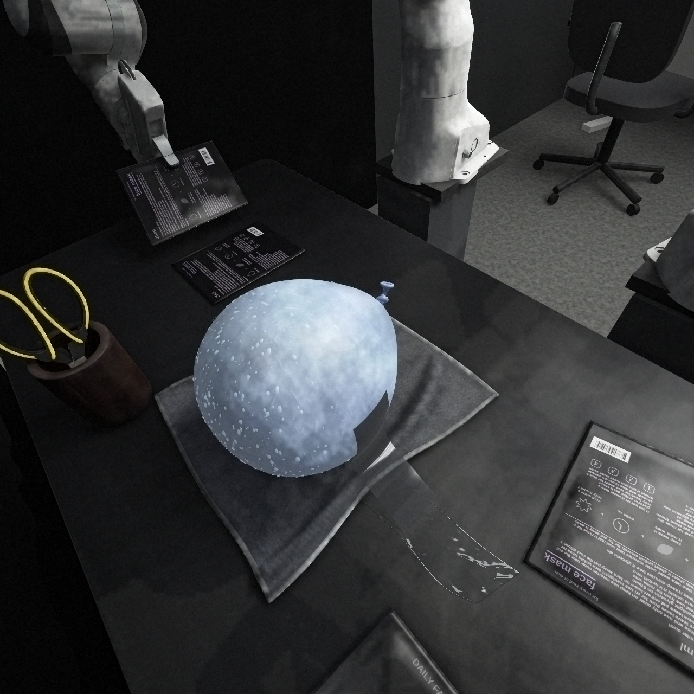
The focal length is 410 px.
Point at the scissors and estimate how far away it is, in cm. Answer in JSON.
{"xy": [82, 334], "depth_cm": 43.9}
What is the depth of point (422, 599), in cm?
34.8
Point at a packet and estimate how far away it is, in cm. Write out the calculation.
Position in the image: (203, 191)
Edge pixels: (133, 208), (227, 166)
Apparent span = sqrt((227 - 133)^2 + (208 - 166)^2) = 103 px
Actual span ≈ 17.8 cm
Depth = focal length * actual span / apparent span = 410 * 17.8 / 103 = 70.9 cm
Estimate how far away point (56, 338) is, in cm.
44.5
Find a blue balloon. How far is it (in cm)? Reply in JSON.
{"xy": [265, 349], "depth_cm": 30.8}
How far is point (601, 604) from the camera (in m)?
0.333
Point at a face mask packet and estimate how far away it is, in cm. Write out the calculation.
Position in the image: (244, 263)
Edge pixels: (192, 284), (279, 233)
Apparent span = sqrt((279 - 192)^2 + (284 - 233)^2) = 101 px
Actual span ≈ 17.3 cm
Depth = focal length * actual span / apparent span = 410 * 17.3 / 101 = 70.2 cm
